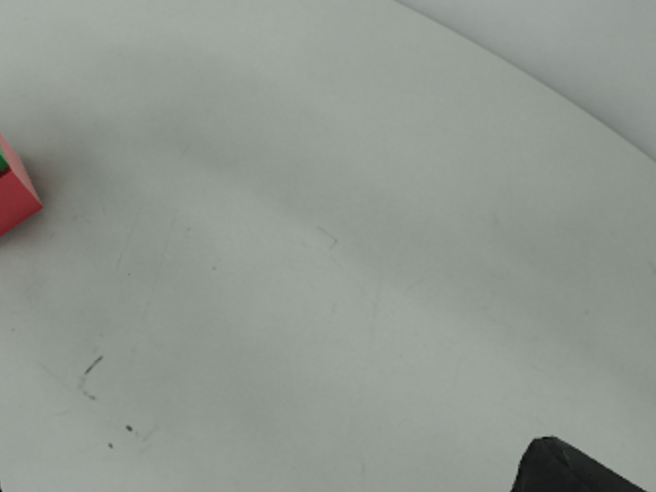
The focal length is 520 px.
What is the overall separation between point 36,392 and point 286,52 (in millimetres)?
286

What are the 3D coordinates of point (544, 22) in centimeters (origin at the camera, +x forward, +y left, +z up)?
(33.0, -16.0, 15.8)

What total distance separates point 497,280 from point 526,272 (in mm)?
22

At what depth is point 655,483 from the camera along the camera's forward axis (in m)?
0.267

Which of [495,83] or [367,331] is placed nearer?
[367,331]

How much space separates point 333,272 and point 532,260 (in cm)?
12.9

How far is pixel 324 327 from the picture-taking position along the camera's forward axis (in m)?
0.289

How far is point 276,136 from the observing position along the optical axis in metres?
0.333

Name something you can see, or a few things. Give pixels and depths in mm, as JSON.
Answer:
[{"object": "red cube", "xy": [10, 201], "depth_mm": 273}]

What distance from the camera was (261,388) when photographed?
273mm

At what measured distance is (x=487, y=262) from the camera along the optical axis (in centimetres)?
31.3

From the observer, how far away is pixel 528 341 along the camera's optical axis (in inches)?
11.66

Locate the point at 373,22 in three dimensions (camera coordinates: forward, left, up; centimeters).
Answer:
(38.2, -3.8, 17.4)

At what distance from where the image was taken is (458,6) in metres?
0.365

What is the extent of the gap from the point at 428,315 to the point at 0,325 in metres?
0.256

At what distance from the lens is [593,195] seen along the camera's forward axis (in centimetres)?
34.0

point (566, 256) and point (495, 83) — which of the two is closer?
point (566, 256)

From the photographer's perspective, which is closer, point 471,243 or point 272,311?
point 272,311
